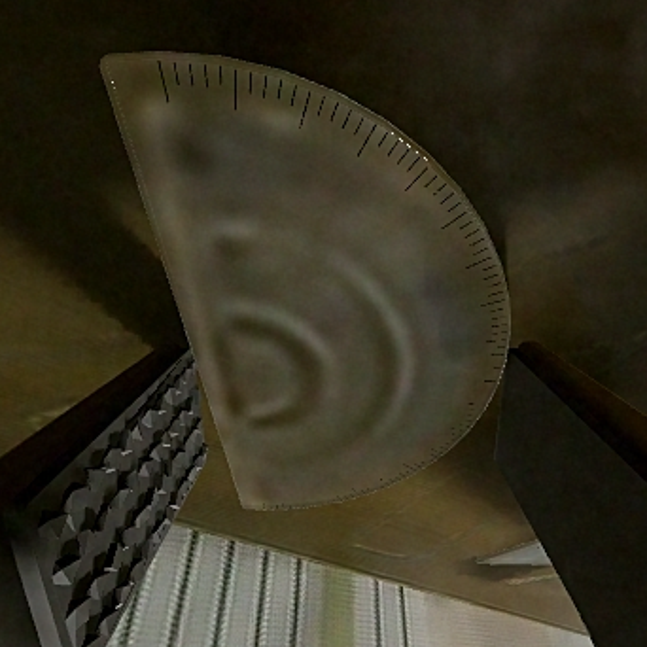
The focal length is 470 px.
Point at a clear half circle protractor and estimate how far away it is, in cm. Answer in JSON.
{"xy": [320, 237], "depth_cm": 7.1}
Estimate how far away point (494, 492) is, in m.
0.158
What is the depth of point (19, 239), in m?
0.089
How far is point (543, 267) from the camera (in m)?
0.094
